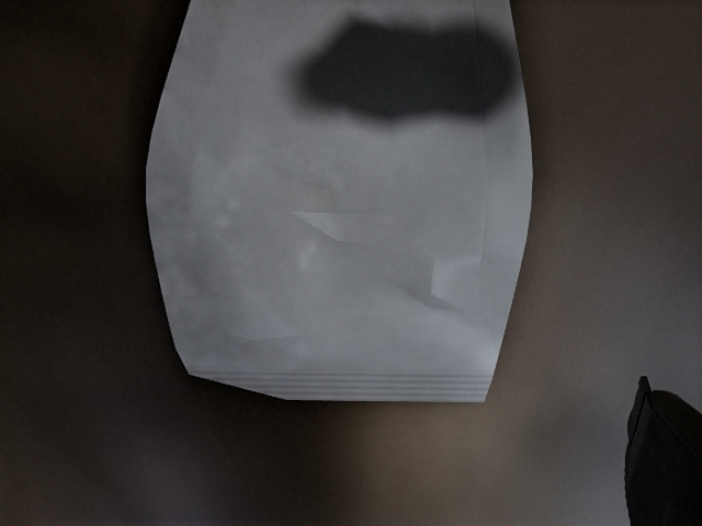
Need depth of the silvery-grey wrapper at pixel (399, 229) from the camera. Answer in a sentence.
The depth is 13.2 cm.
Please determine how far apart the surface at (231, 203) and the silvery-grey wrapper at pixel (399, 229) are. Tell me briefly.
Around 2.7 cm.
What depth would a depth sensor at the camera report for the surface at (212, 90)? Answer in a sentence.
The camera is 12.0 cm from the surface at (212, 90).
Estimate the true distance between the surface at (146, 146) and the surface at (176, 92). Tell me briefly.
About 1.6 cm.
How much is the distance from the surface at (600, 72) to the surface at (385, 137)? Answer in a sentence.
I'd say 3.6 cm.
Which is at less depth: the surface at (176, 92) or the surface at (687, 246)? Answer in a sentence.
The surface at (176, 92) is nearer.
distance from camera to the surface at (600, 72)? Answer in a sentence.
The camera is 12.9 cm from the surface at (600, 72).
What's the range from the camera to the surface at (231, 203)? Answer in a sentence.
It's about 13.0 cm away.
